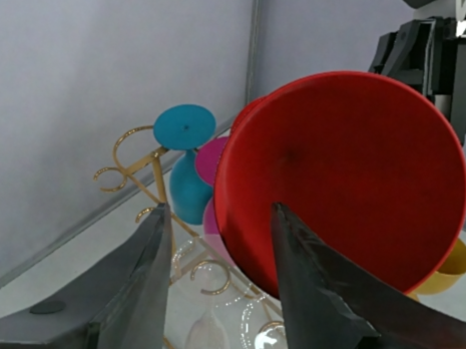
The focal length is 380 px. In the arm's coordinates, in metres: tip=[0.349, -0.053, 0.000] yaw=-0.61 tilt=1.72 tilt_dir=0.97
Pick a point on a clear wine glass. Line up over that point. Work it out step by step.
Clear wine glass: pixel (200, 259)
Going straight down, the gripper lands at: (220, 209)
Offset right in the picture ≈ -0.011 m
Offset up in the picture ≈ 0.087 m, ignoring height (the point only appears below the landing spot because of the viewpoint)
Picture right, in the arm's axes = (cos(yaw), sin(yaw)) = (cos(-0.61), sin(-0.61)) = (0.820, -0.573)
Picture up, in the arm's axes = (-sin(yaw), cos(yaw)) = (0.573, 0.820)
Move = offset right × picture right + offset up × picture up = -0.011 × (0.820, -0.573) + 0.087 × (0.573, 0.820) = (0.041, 0.078) m
New position = tip + move = (0.349, -0.053) + (0.041, 0.078) = (0.390, 0.025) m
Length of the move = √(0.041² + 0.078²) = 0.088 m
Lined up before the move (within 0.02 m)? 0.088 ≥ 0.02, so no
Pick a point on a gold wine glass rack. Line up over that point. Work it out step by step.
Gold wine glass rack: pixel (161, 189)
Going straight down, the gripper lands at: (220, 209)
Offset right in the picture ≈ -0.064 m
Offset up in the picture ≈ 0.220 m
Picture right, in the arm's axes = (cos(yaw), sin(yaw)) = (cos(-0.61), sin(-0.61)) = (0.820, -0.573)
Picture up, in the arm's axes = (-sin(yaw), cos(yaw)) = (0.573, 0.820)
Move = offset right × picture right + offset up × picture up = -0.064 × (0.820, -0.573) + 0.220 × (0.573, 0.820) = (0.074, 0.217) m
New position = tip + move = (0.349, -0.053) + (0.074, 0.217) = (0.423, 0.164) m
Length of the move = √(0.074² + 0.217²) = 0.229 m
Lined up before the move (within 0.02 m)? 0.229 ≥ 0.02, so no
